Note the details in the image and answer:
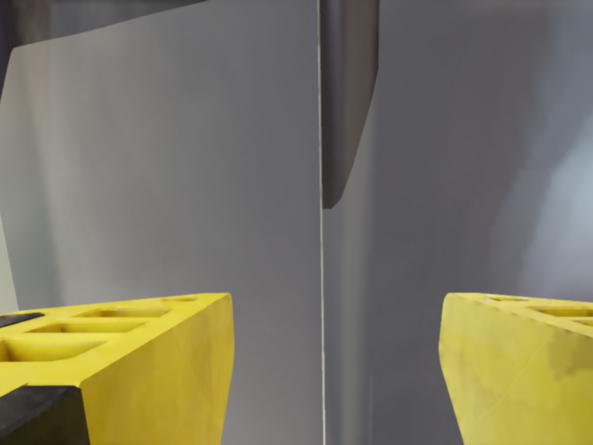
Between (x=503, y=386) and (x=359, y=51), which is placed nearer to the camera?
(x=503, y=386)

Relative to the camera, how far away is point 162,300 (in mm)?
83

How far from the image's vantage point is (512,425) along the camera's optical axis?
0.227 feet

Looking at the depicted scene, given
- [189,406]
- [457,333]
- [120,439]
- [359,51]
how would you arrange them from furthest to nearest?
1. [359,51]
2. [457,333]
3. [189,406]
4. [120,439]

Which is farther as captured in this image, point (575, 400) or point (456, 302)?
point (456, 302)

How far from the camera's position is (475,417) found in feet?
0.27

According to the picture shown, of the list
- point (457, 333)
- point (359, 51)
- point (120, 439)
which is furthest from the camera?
point (359, 51)

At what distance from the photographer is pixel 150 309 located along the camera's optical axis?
75mm

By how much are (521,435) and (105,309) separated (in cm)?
5.9

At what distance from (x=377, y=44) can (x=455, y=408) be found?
8.5cm

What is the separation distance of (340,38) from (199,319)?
81 millimetres

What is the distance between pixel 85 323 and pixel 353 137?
0.09 metres

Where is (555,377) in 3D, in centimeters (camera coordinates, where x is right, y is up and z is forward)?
(2.9, -1.8, 5.8)

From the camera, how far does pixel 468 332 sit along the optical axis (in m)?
0.08

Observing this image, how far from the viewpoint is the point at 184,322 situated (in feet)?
0.20

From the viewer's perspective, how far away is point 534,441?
63 millimetres

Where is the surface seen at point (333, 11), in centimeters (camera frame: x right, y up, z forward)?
(0.9, 5.0, 12.1)

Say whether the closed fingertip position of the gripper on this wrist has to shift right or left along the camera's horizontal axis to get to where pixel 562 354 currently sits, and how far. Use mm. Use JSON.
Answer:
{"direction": "right", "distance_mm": 22}

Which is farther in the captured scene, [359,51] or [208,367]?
[359,51]

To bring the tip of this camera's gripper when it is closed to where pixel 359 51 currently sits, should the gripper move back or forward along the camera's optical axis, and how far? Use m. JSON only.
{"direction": "forward", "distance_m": 0.026}

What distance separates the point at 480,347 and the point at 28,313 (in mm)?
66

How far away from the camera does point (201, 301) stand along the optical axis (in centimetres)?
8.1

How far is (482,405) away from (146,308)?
53 mm

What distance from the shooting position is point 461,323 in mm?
88

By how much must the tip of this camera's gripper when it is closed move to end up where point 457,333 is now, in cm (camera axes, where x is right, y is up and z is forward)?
(2.0, 0.0, -0.9)

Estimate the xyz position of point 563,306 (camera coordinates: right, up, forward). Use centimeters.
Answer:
(3.9, -1.2, 7.5)

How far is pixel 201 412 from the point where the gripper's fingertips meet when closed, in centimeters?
3.4
